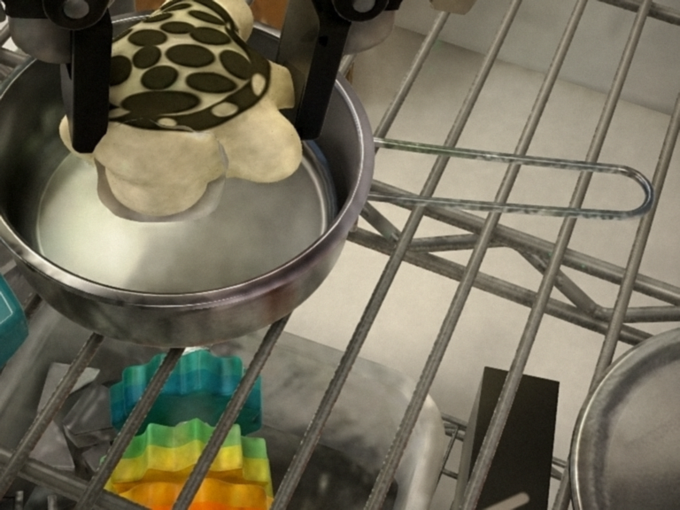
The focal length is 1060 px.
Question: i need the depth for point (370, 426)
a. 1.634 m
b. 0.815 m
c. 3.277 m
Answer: b

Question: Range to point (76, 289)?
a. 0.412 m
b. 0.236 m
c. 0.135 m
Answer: b

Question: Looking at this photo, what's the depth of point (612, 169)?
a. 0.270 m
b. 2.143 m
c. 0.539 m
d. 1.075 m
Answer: a

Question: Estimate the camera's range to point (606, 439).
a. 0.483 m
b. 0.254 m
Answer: b

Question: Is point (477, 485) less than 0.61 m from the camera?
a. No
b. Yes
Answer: b

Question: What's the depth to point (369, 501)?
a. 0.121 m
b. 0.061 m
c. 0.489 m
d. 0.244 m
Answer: d

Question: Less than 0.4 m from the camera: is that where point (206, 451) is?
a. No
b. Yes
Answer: b

